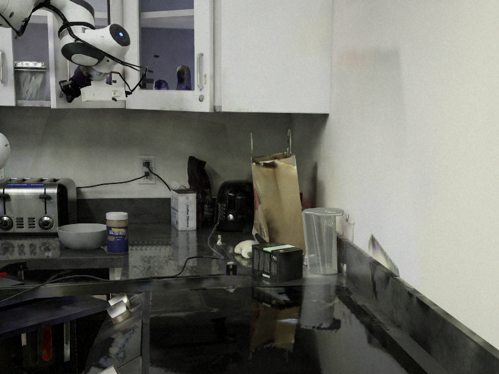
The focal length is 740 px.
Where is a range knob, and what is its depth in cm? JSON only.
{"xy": [119, 310], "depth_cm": 173.0}
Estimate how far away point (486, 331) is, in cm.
128.6
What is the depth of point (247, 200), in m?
2.767
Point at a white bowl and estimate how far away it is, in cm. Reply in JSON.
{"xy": [79, 231], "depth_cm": 252.7}
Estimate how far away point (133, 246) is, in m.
2.504
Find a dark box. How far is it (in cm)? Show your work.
Location: (279, 254)
Opposite edges: (251, 262), (302, 262)
Span in the image = 302 - 251 = 51 px
Physical span ≈ 15.3 cm
Distance from the camera = focal length · physical span / span in the image = 740 · 15.3 / 51 = 222.0 cm
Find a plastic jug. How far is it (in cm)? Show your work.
Location: (326, 264)
Opposite edges: (305, 243), (336, 242)
Span in the image = √((336 - 305)² + (243 - 242)²) = 31 px
Physical span ≈ 9.4 cm
Distance from the camera = focal length · physical span / span in the image = 740 · 9.4 / 31 = 224.4 cm
